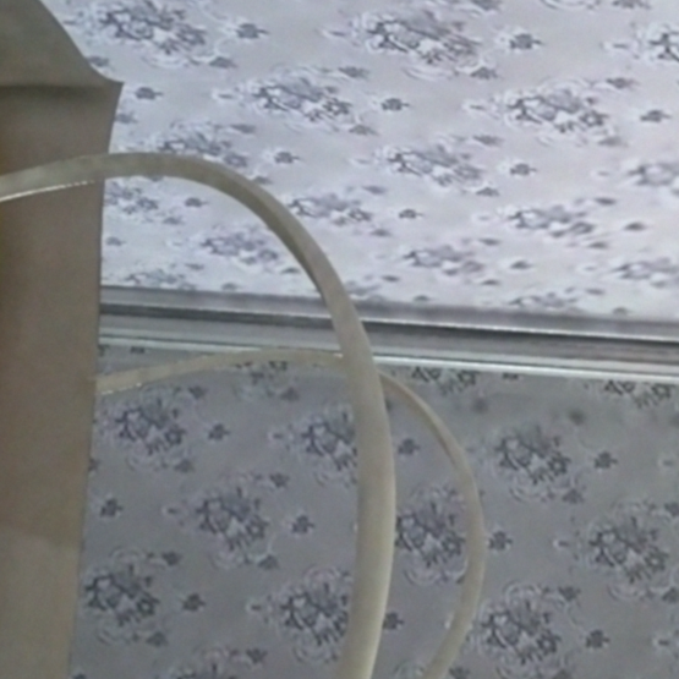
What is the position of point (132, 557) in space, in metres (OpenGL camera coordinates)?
(-0.136, -0.143, -0.920)

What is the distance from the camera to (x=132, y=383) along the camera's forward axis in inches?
11.93

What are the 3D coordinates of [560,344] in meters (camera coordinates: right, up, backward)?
(0.145, -0.003, -0.915)

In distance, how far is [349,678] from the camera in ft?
0.44

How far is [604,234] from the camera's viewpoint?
81.0 cm

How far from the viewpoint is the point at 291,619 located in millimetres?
893

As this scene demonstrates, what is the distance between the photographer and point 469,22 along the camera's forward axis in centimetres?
63.9

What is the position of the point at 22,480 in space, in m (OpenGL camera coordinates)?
(-0.066, -0.029, -0.295)

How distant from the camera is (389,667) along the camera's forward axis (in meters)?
0.87

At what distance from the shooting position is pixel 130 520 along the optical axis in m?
0.93

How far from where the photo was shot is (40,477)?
29.4 centimetres

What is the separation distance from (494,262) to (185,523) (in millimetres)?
267

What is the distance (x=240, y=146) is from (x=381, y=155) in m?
0.08

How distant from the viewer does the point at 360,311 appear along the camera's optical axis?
93.2 cm
